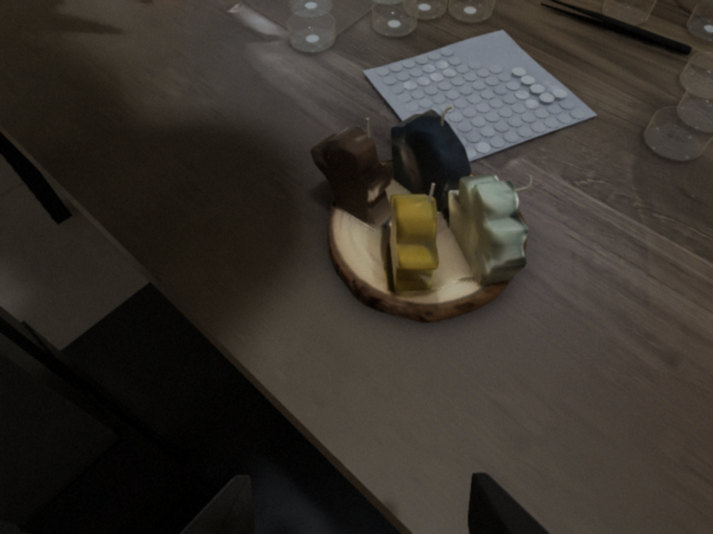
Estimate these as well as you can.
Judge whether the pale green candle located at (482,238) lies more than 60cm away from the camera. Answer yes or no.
No

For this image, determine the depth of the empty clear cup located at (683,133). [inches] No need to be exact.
That's 13in.

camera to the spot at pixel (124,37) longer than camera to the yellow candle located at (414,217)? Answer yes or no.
Yes

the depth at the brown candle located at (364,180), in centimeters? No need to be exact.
About 25cm.

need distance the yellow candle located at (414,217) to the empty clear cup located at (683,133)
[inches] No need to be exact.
I'd say 9in.

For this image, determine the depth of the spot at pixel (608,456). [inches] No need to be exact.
Close to 9in.

